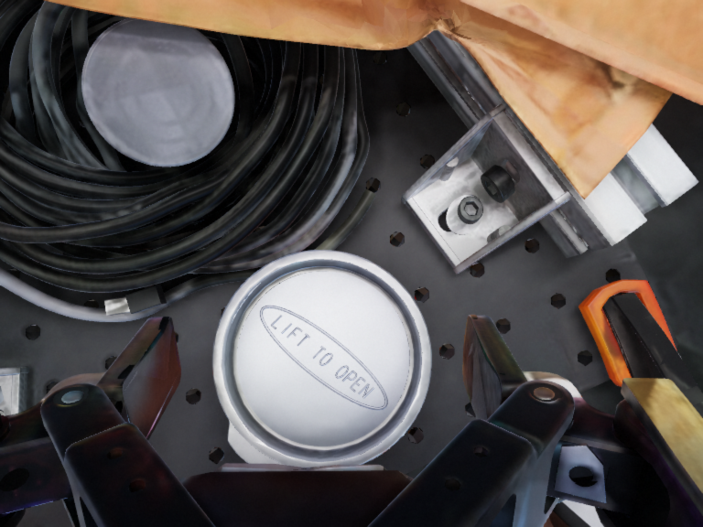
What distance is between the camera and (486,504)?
7.7cm

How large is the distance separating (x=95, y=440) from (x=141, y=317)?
12.8 centimetres

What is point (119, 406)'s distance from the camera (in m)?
0.118

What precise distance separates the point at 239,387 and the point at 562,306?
13.5 cm

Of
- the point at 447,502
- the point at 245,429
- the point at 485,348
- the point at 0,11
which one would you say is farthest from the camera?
the point at 0,11

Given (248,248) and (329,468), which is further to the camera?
(248,248)

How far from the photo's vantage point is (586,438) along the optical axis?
104 mm

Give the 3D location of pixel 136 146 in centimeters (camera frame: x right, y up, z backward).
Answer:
(-6.5, 3.5, -15.6)

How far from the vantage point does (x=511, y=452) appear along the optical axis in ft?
0.281

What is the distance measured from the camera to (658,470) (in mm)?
92

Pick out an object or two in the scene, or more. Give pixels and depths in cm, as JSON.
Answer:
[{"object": "grey cylinder", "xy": [170, 81], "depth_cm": 15.5}]

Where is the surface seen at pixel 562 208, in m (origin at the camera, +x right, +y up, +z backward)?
(0.077, 0.020, -0.190)

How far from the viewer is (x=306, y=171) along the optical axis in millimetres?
221

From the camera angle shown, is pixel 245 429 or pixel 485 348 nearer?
pixel 485 348

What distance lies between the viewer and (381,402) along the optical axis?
0.528 ft

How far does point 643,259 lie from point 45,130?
0.817 ft

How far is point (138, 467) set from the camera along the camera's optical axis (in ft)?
0.274

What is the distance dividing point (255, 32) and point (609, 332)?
0.168 metres
